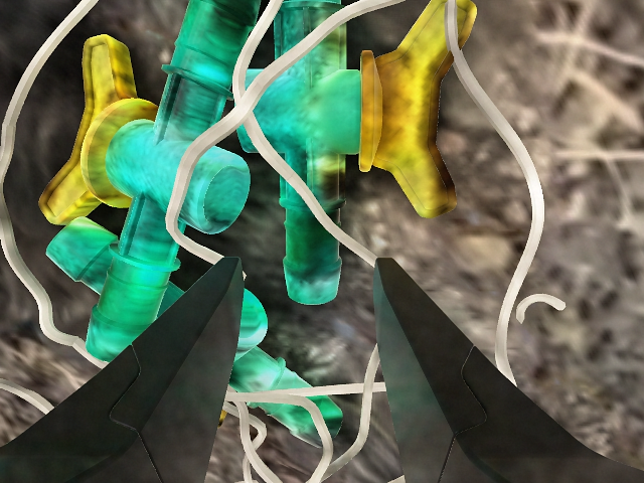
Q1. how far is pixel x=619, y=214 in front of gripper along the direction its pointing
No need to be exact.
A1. 2 cm

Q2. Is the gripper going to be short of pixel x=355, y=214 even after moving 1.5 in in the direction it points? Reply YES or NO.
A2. NO

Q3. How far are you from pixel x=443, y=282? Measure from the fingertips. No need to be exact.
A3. 5 cm

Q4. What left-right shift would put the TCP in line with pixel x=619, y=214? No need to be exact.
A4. 9 cm right

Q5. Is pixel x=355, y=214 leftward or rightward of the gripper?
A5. right

